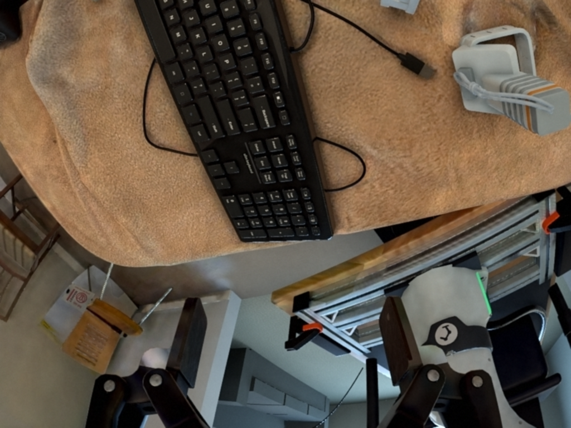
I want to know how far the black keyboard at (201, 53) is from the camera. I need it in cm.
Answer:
22.4 cm
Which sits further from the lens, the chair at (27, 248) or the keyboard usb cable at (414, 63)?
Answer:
The chair
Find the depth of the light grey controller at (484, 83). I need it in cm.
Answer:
18.2 cm
